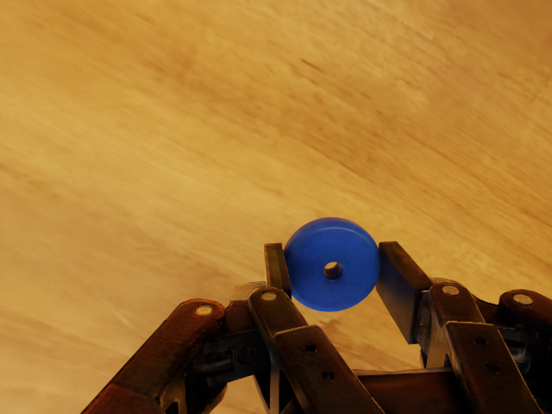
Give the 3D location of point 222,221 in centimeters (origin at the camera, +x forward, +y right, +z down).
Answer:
(22.6, -2.9, 0.8)

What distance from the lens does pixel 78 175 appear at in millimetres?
213

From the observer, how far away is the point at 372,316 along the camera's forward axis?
0.252m

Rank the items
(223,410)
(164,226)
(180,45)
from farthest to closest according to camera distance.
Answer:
(223,410) > (164,226) > (180,45)

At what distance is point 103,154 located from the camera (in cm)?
21.1

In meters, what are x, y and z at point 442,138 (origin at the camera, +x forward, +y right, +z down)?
(0.221, 0.087, -0.036)

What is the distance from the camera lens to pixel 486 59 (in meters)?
0.210

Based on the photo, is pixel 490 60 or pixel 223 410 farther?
pixel 223 410

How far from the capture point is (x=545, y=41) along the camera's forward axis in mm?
210

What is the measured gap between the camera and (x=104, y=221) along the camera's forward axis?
22.1 cm

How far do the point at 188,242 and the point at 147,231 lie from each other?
2.2 cm

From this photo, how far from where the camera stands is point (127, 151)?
211 millimetres

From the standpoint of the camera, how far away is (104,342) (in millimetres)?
244

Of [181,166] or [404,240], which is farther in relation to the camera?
[404,240]

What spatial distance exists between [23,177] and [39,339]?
94 millimetres

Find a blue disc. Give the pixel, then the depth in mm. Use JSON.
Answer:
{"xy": [325, 242], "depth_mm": 158}

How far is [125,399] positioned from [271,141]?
0.151 meters

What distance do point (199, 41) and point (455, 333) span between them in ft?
0.538
